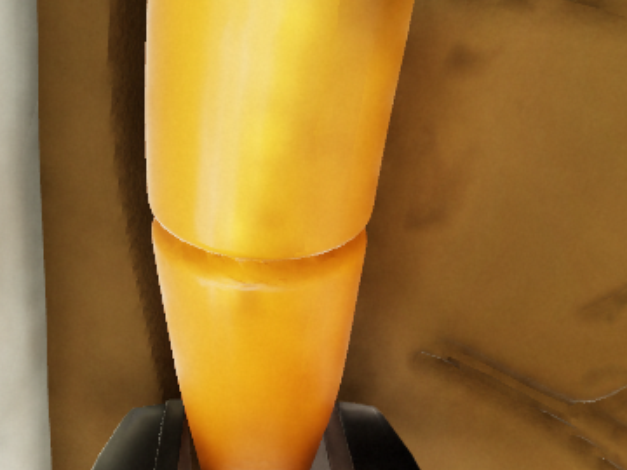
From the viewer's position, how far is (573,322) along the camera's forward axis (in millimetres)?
104

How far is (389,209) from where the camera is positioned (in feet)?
0.361

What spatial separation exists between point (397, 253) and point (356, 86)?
55 mm

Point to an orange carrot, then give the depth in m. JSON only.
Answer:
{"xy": [242, 289], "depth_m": 0.069}

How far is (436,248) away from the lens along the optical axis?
0.109m

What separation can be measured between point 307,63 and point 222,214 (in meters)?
0.018

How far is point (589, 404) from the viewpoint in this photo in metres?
0.112

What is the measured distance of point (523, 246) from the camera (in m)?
0.104

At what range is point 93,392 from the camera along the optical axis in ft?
0.386

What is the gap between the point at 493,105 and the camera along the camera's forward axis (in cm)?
9.8

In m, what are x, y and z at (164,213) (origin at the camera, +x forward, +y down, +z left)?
(0.070, -0.002, 0.019)

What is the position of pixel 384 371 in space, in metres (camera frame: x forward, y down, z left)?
(0.124, 0.030, -0.015)

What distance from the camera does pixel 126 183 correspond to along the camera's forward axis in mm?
95
